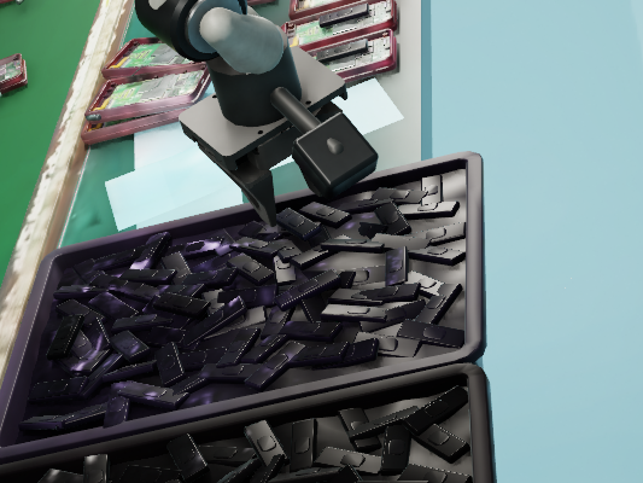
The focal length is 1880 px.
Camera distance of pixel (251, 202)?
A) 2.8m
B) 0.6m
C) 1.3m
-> C
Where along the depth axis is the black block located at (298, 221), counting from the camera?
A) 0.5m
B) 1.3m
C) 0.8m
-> B
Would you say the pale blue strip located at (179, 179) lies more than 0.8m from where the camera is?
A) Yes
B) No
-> A
